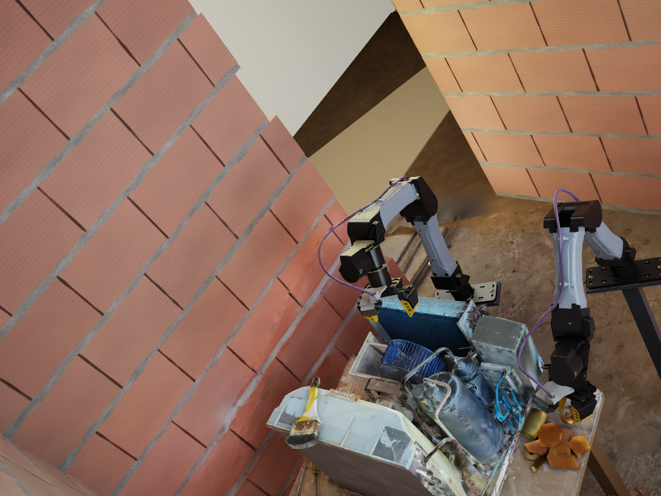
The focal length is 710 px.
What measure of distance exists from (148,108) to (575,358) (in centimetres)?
134.2

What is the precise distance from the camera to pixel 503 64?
267.7cm

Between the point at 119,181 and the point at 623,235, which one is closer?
the point at 119,181

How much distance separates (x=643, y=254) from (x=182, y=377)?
1807 mm

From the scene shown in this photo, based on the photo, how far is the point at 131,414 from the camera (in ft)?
7.180

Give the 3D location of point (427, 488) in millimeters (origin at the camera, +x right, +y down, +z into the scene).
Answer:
(209, 517, 1534)

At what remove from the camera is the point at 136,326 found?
2.151m

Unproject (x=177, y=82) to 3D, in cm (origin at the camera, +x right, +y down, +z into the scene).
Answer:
(-45.4, -48.8, 211.3)

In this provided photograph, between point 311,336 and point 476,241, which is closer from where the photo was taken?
point 311,336

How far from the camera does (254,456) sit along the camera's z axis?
2562mm

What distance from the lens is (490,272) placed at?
3118 mm

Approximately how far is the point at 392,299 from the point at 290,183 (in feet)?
2.302

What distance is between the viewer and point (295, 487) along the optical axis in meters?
2.040

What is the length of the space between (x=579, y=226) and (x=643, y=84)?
108.4cm

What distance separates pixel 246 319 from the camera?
7.994ft

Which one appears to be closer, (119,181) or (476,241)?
(119,181)

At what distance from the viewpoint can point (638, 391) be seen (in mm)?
2436
